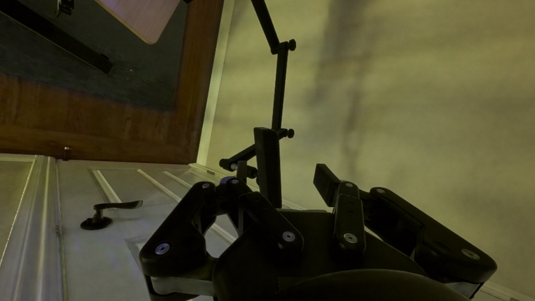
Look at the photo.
- Vertically, in the tool's frame, how far is it from the tool tip's line to the spot at (x=91, y=263)? Give it in centimetres.
- 25.1 cm down.
- Operator check: the spot at (x=139, y=248) left or right of TCP?
- Left.
- Looking at the gripper, is the spot at (x=91, y=263) off to its left or its right?
- Left.
- The spot at (x=203, y=298) is the target. How far do I shift sideways and vertically to align? Give it in centimetres.
- 11.8 cm to the left, 28.2 cm down.
- How far should I advance the hand so its fingertips are level with the spot at (x=203, y=298)? Give it in centimetres.
- Roughly 5.0 cm.
